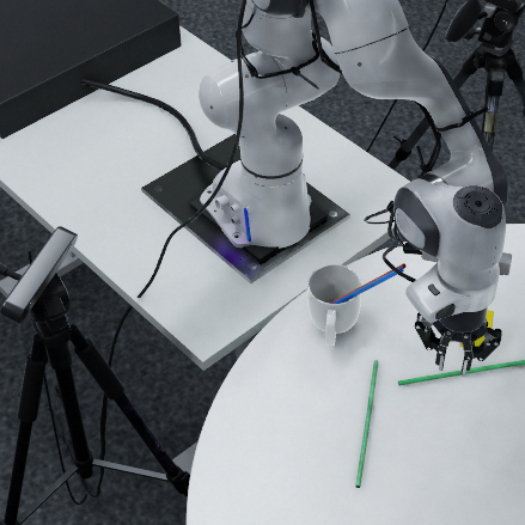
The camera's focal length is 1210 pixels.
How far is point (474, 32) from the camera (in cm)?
243.2
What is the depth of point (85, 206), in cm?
233.1
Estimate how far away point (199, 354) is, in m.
2.061
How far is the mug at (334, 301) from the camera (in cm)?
212.1
